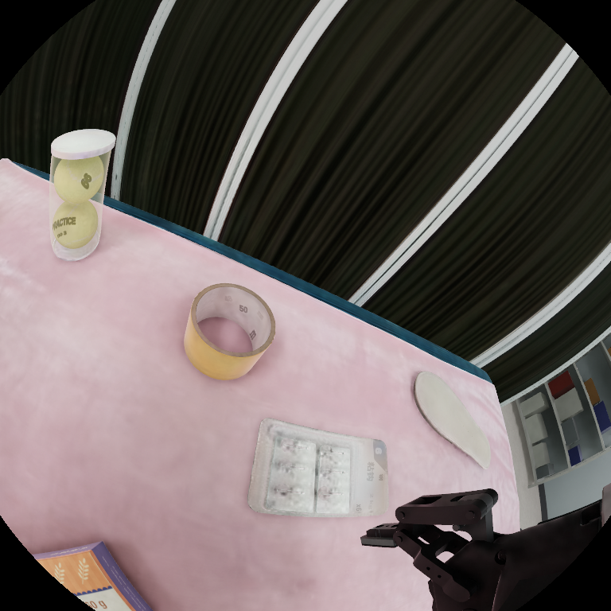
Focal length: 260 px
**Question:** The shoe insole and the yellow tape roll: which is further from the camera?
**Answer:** the shoe insole

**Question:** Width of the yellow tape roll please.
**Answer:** about 8.0 cm

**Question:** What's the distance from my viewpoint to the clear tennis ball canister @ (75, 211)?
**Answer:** about 18.3 cm

